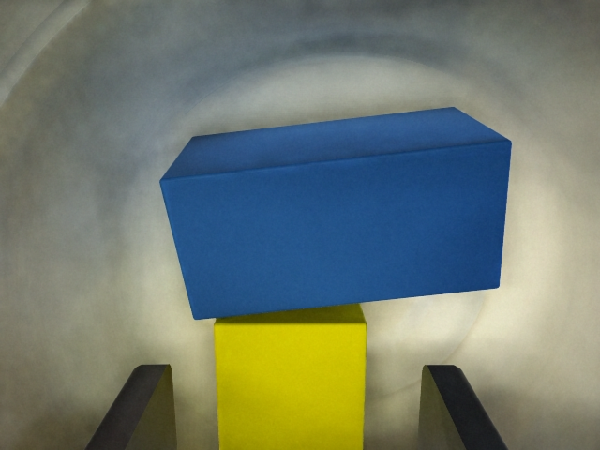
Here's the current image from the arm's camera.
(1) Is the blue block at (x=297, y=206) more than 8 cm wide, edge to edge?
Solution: no
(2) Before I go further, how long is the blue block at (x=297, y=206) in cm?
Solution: 5.9 cm
